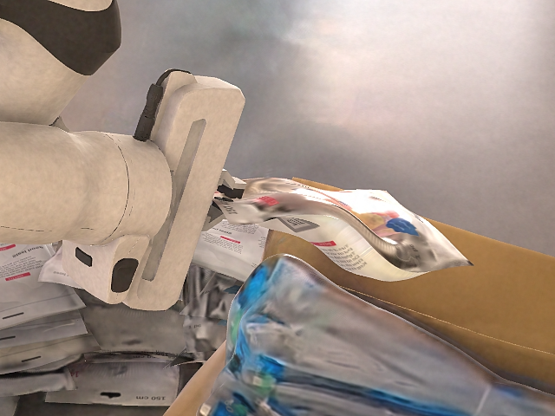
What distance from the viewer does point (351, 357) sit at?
1191 millimetres

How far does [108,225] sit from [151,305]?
0.12 meters

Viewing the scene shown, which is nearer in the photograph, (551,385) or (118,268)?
(118,268)

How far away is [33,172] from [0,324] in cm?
73.2

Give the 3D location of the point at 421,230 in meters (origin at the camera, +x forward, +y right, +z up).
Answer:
(1.015, 0.134, -0.021)

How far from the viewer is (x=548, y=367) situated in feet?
4.07

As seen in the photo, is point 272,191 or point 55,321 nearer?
point 272,191

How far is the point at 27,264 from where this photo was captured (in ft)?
4.97

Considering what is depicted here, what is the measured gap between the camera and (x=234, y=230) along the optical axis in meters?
1.56

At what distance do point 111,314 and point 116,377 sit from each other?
9.6cm

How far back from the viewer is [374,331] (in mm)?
1218

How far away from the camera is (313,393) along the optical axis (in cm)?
118.8

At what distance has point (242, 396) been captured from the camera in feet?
3.89

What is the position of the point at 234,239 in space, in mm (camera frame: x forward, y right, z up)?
(1540, -60, -45)

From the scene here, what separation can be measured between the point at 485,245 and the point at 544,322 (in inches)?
5.50

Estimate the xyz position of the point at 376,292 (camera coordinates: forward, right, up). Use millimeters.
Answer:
(1279, 116, -99)

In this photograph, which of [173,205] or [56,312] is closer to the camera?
[173,205]

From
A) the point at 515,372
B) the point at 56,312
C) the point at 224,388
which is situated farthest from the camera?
the point at 56,312

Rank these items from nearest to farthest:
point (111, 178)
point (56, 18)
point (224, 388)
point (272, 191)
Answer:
point (56, 18) < point (111, 178) < point (272, 191) < point (224, 388)

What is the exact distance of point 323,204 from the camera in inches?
36.71

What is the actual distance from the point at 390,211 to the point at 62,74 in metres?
0.39

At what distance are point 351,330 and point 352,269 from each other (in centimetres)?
24.6

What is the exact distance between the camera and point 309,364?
1156 millimetres
